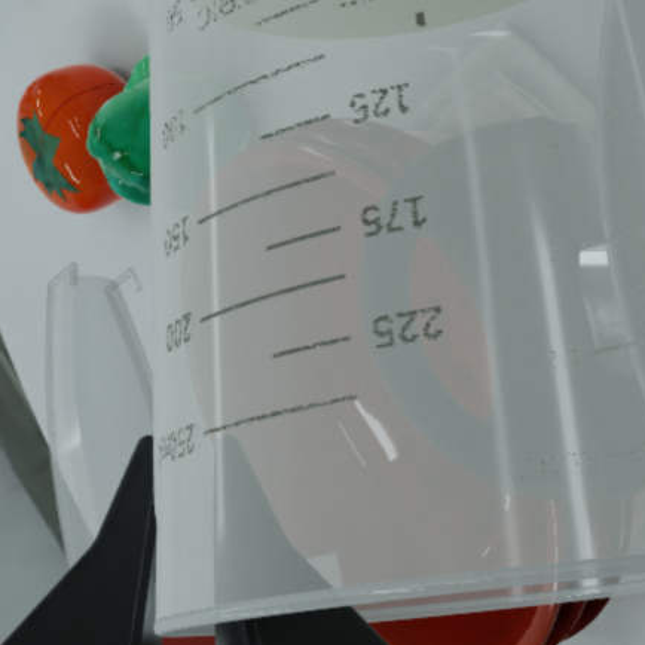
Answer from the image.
Prompt: Nearer to camera: point (98, 257), or the clear measuring cup located at (476, 260)?
Response: the clear measuring cup located at (476, 260)

Prompt: Could you work out the distance between point (98, 257) and the clear measuring cup located at (476, 260)? (in cm)
Response: about 55.1 centimetres

Prompt: what is distance of point (26, 363) to the camera
(in cm)
Response: about 80.4 centimetres

Prompt: depth of point (43, 240) relative to point (107, 641), how much more
(in cm)
Response: about 57.7 centimetres

Prompt: Which of these is closer to the viewer: point (183, 642) or point (620, 626)?
Response: point (620, 626)

Prompt: From this vantage point, how far off is point (531, 642)? (in cm)
Response: about 39.2 centimetres

Prompt: Between point (107, 641) and point (43, 240), how far is it? (in cm)
Response: about 59.2 centimetres

Prompt: How much distance lies between point (26, 363) and point (531, 642), point to point? (in cm)
Response: about 46.7 centimetres

